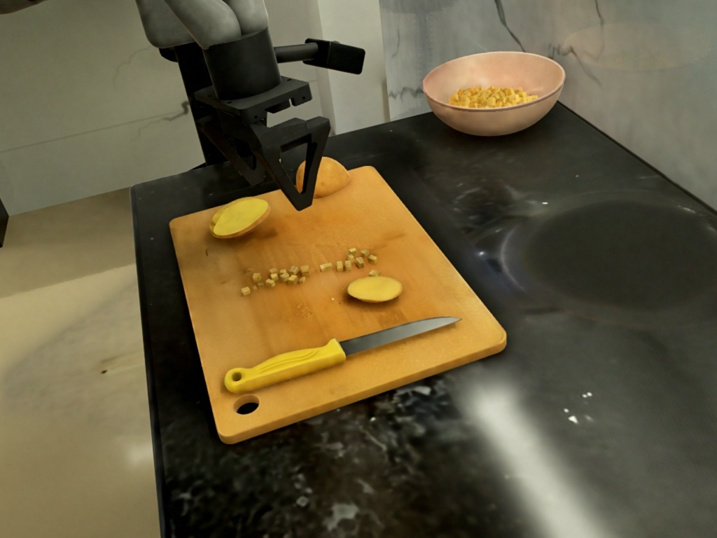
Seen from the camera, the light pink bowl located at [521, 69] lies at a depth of 35.6 inches.
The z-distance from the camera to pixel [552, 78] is 34.0 inches.
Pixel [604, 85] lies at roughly 31.2 inches from the camera.
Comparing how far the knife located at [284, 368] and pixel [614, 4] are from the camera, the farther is pixel [614, 4].
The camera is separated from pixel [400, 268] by 25.4 inches.
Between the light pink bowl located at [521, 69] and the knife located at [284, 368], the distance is 22.1 inches.
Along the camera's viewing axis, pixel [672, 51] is 26.4 inches out.
